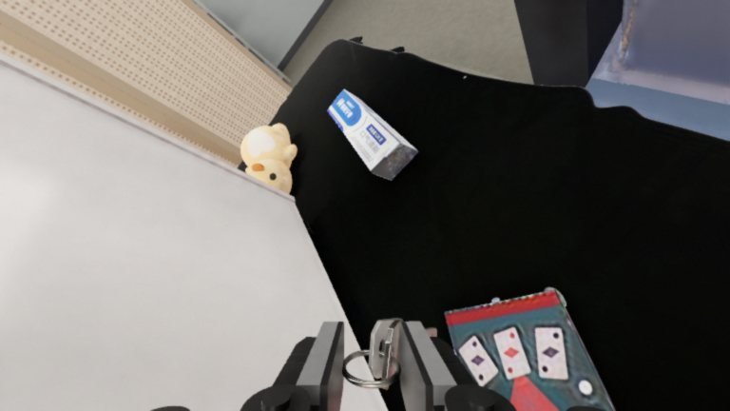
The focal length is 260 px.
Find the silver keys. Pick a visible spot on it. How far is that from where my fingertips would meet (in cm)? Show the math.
Where the fingertips would meet: at (372, 361), depth ≈ 8.3 cm
Silver keys: at (389, 359), depth ≈ 8.5 cm
Forward = object depth − fingertip depth = 8.5 − 8.3 = 0.2 cm
Right of the fingertips ≈ 0.6 cm
Down from the fingertips ≈ 0.1 cm
Straight-line distance = √(forward² + right² + down²) = √(0.2² + 0.6² + 0.1²) = 0.6 cm
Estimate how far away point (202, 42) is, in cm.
104.6
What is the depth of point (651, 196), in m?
0.21
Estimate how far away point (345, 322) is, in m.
0.27
